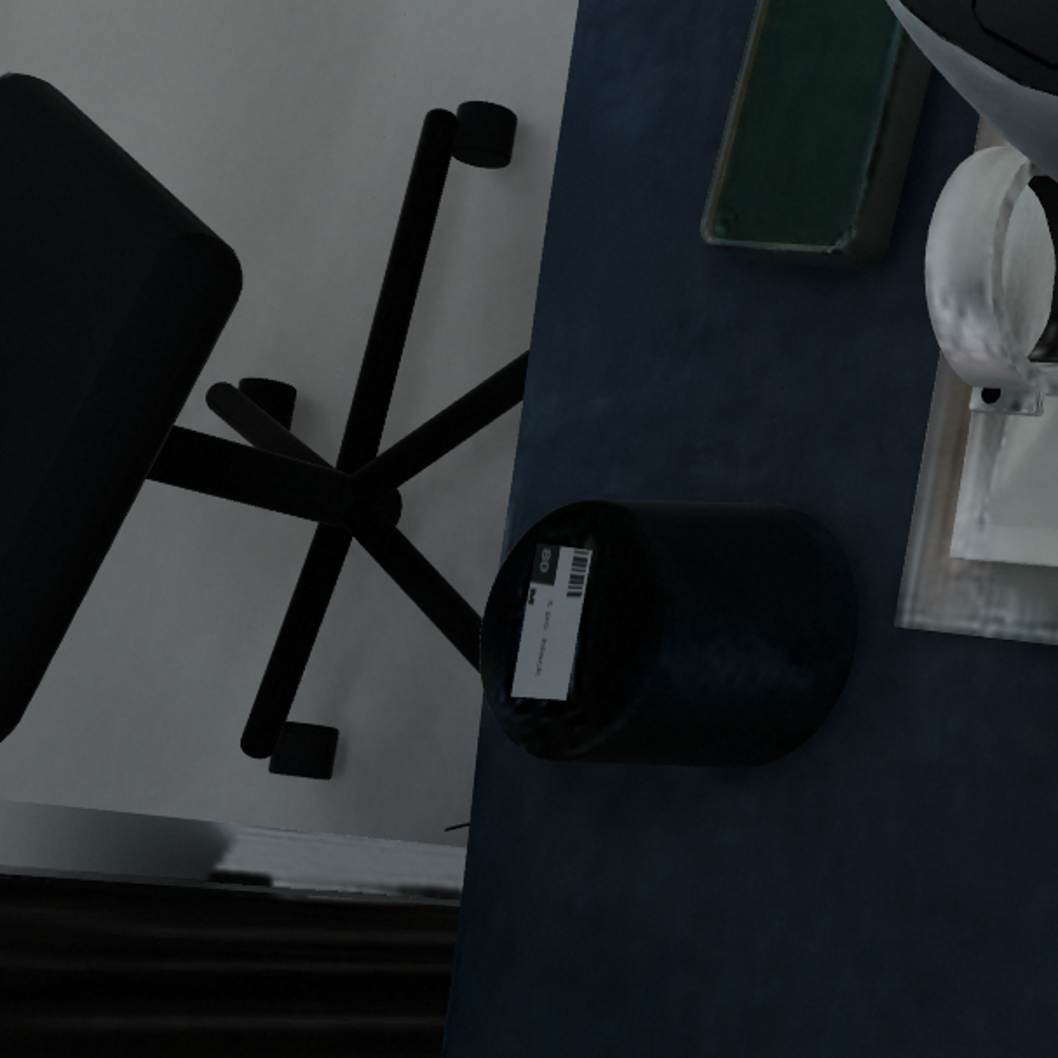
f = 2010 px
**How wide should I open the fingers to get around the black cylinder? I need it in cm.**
My estimate is 8.4 centimeters.

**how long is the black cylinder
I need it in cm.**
About 12.3 centimeters.

